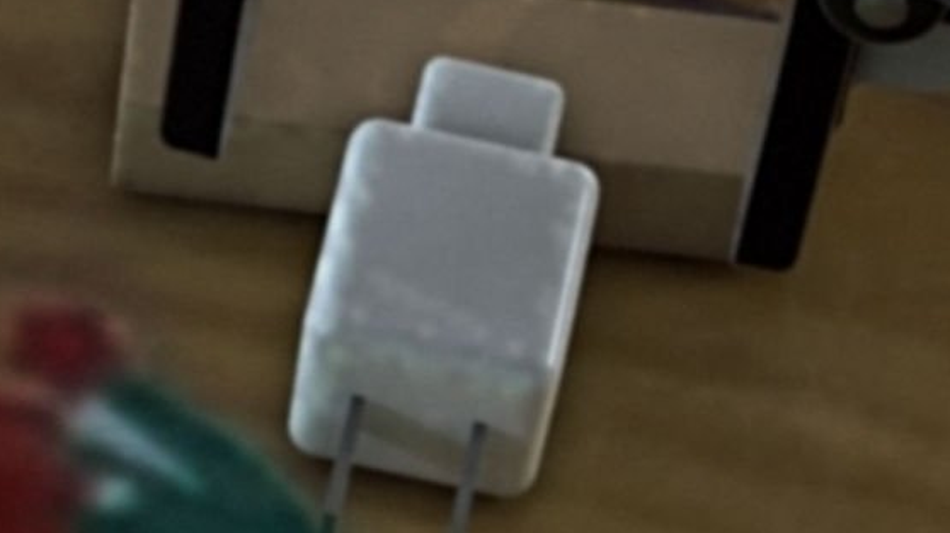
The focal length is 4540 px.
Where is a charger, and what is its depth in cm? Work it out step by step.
Position in the image: (448, 210)
Edge pixels: (404, 474), (494, 68)
Size in the image = sqrt((494 - 404)**2 + (474 - 68)**2) = 416 px
Physical size ~ 4.5 cm
Distance from the camera = focal length * physical size / size in the image = 4540 * 4.5 / 416 = 49.1 cm
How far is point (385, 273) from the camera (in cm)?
45.5
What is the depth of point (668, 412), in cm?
48.5
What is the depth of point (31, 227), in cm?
48.6
